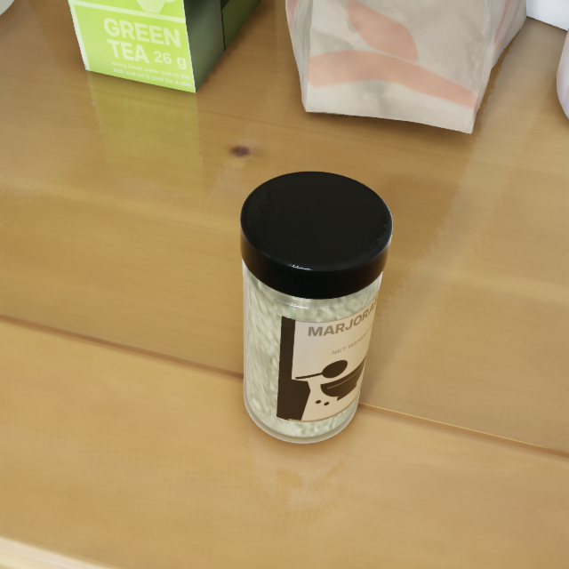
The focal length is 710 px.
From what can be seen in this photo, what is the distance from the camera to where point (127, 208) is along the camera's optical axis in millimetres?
336

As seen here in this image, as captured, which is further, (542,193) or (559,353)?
(542,193)

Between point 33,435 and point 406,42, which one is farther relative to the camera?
point 406,42

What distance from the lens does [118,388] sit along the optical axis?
0.904 ft

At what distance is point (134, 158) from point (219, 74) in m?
0.082

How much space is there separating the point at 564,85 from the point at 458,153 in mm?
72

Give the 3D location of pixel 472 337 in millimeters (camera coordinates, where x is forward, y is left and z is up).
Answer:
(292, -77, -22)

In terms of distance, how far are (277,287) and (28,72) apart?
27.7 cm

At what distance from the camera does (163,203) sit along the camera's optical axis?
33.9 cm

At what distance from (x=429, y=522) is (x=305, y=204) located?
119 millimetres

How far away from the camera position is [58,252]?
1.046ft

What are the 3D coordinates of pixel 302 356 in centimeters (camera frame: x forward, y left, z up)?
(21.9, -0.6, -2.2)

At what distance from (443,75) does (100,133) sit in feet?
0.577

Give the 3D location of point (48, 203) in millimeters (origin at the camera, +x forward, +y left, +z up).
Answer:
(338, 113, 39)

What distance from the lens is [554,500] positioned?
0.249 metres

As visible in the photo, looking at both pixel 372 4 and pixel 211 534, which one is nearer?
pixel 211 534

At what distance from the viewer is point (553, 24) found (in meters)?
0.437

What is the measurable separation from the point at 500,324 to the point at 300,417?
0.104 meters

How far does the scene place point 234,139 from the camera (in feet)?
1.209

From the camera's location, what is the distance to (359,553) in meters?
0.237

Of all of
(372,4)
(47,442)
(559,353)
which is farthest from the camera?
(372,4)

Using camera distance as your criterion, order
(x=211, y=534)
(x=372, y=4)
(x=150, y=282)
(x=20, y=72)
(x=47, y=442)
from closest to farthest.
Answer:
1. (x=211, y=534)
2. (x=47, y=442)
3. (x=150, y=282)
4. (x=372, y=4)
5. (x=20, y=72)

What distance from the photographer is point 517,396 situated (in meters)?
0.274
